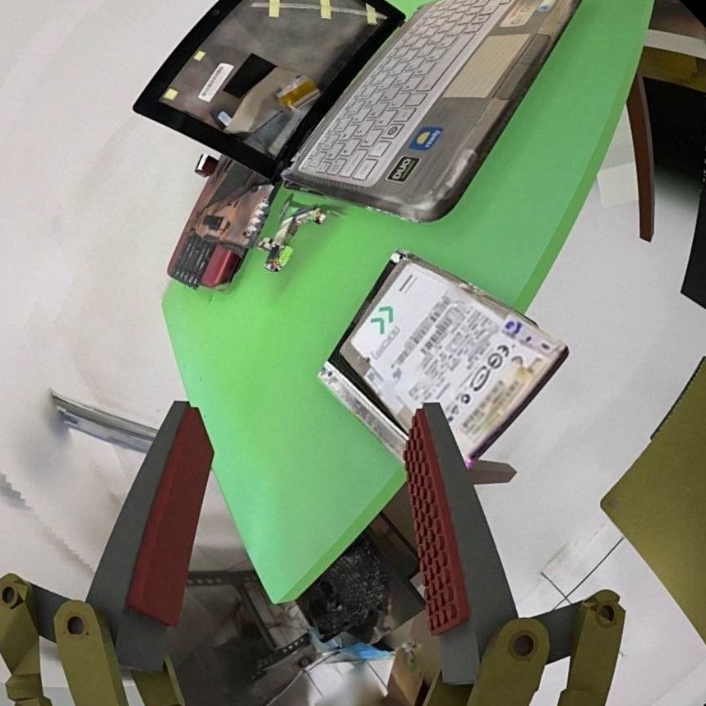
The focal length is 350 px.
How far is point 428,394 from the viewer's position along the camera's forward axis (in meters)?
0.15

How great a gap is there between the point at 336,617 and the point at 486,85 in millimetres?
893

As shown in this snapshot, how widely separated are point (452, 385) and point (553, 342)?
0.147 feet

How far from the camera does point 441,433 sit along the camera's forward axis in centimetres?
8.4

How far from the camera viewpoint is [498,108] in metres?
0.15

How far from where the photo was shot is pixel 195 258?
0.37 m

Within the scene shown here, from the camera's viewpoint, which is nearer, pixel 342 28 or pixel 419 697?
pixel 342 28

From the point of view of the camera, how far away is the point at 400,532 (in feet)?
2.08

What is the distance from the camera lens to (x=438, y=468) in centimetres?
7.7

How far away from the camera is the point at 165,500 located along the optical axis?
64 mm

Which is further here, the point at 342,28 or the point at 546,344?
the point at 342,28

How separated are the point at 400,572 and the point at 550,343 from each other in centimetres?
64.3

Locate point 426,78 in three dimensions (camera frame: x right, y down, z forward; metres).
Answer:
(0.058, -0.199, 0.197)

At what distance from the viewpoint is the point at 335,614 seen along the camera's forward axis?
633mm

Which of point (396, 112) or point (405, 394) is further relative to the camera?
point (396, 112)

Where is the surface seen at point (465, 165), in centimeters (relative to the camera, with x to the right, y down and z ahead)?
(5.9, -9.5, 15.5)

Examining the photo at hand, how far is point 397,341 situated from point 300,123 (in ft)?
0.84
